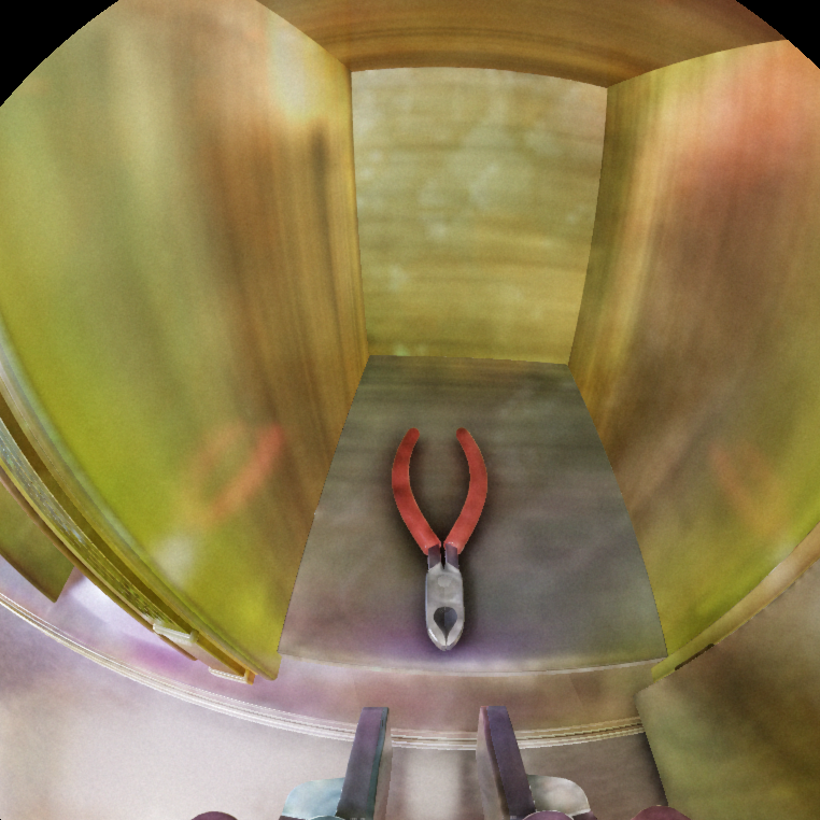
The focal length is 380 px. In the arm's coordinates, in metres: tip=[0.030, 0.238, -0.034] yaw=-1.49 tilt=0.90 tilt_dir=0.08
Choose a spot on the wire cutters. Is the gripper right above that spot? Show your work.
Wire cutters: pixel (449, 582)
Where the gripper would land: (432, 741)
Gap right in the image: about 0.007 m
Gap up in the image: about 0.062 m
Image right, in the arm's axes = (cos(yaw), sin(yaw)) = (cos(-1.49), sin(-1.49)) = (0.081, -0.997)
Image up, in the arm's axes = (-sin(yaw), cos(yaw)) = (0.997, 0.081)
Move = gap right * image right + gap up * image up = 0.007 * (0.081, -0.997) + 0.062 * (0.997, 0.081) = (0.062, -0.002) m
New position = tip + move = (0.030, 0.238) + (0.062, -0.002) = (0.092, 0.236) m
Distance to move = sqrt(0.062^2 + (-0.002)^2) = 0.062 m
Lined up (within 0.02 m)? 0.062 >= 0.02, so no
